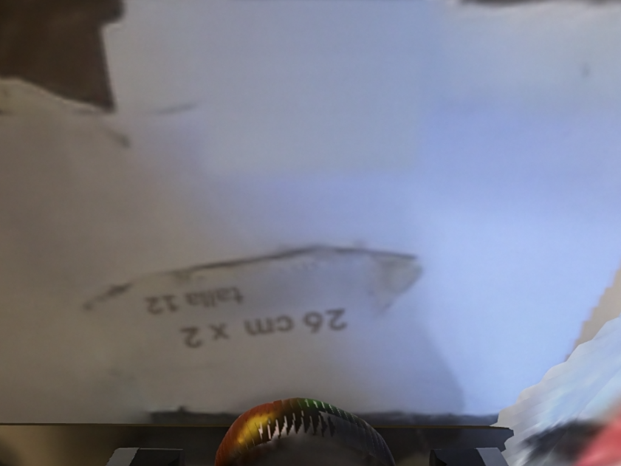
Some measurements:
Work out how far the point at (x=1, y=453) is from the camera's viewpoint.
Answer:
~12.8 centimetres
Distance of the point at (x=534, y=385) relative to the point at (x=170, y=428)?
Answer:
~8.6 centimetres
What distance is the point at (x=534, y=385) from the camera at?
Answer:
~12.0 centimetres
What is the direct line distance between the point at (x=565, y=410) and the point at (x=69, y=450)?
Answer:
~11.8 centimetres
